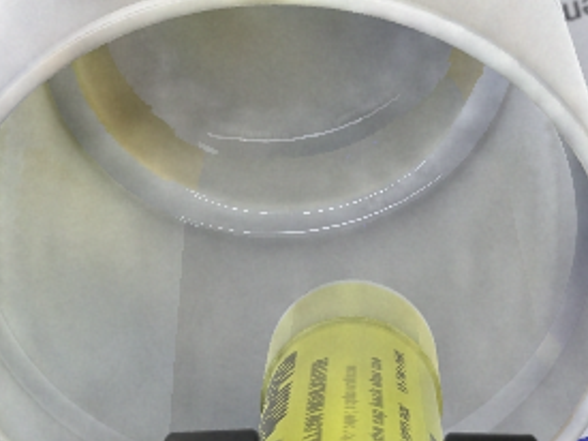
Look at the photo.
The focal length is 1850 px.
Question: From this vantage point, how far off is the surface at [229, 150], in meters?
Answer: It's about 0.319 meters away.

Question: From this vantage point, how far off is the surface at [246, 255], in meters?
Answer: It's about 0.309 meters away.

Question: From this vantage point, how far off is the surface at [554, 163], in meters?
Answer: It's about 0.260 meters away.

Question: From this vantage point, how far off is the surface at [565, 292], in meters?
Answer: It's about 0.247 meters away.

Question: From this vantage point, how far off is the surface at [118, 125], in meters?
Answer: It's about 0.308 meters away.

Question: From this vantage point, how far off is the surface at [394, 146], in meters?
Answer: It's about 0.315 meters away.

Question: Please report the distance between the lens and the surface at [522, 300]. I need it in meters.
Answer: Maybe 0.262 meters.

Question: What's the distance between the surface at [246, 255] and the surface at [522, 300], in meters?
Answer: Just about 0.062 meters.

